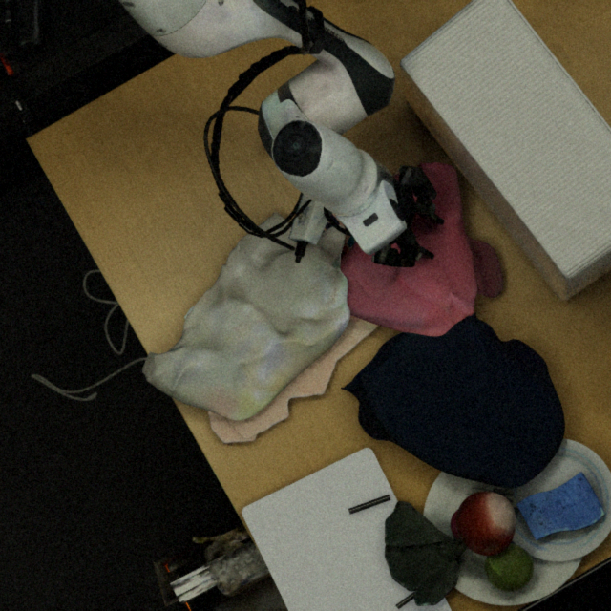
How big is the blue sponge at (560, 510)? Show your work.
Actual span ≈ 10.1 cm
Opposite edges: (528, 526), (595, 494)
Span in the image = √((595 - 528)² + (526 - 494)²) = 74 px
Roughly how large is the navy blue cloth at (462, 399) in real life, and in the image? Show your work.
Actual span ≈ 28.3 cm
Opposite edges: (379, 347), (553, 456)
Span in the image = √((553 - 379)² + (456 - 347)²) = 205 px
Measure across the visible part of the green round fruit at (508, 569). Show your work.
Actual span ≈ 6.6 cm
Opposite edges: (487, 580), (531, 558)
Span in the image = √((531 - 487)² + (580 - 558)²) = 49 px
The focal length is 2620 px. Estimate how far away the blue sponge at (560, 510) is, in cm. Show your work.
Depth = focal length × actual span / span in the image = 2620 × 10.1 / 74 = 357.6 cm
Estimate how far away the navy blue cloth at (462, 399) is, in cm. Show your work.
Depth = focal length × actual span / span in the image = 2620 × 28.3 / 205 = 361.7 cm
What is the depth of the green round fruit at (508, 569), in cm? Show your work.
Depth = focal length × actual span / span in the image = 2620 × 6.6 / 49 = 352.9 cm
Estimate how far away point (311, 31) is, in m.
3.231
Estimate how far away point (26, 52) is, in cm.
366.5
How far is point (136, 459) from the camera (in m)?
4.350
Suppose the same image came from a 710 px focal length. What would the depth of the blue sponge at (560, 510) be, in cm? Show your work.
Depth = focal length × actual span / span in the image = 710 × 10.1 / 74 = 96.9 cm
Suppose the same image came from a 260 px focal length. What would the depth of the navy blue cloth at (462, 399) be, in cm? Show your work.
Depth = focal length × actual span / span in the image = 260 × 28.3 / 205 = 35.9 cm
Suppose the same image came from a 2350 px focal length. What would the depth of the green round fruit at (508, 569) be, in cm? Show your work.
Depth = focal length × actual span / span in the image = 2350 × 6.6 / 49 = 316.5 cm
